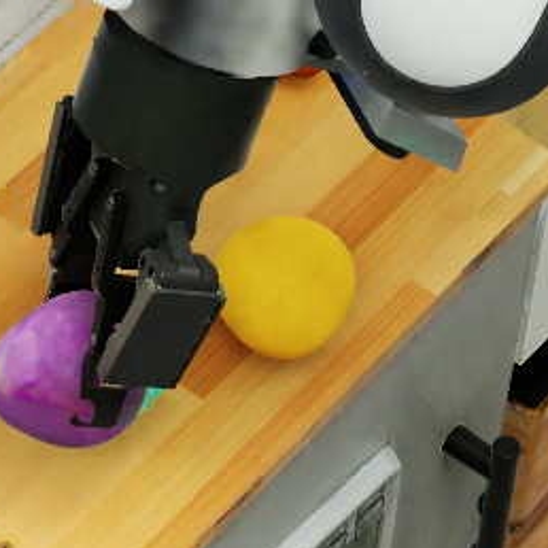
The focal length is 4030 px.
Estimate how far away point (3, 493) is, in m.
1.812
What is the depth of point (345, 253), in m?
1.841
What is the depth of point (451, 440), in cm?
202.8
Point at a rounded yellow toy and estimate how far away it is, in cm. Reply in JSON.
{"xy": [268, 272], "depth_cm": 182.3}
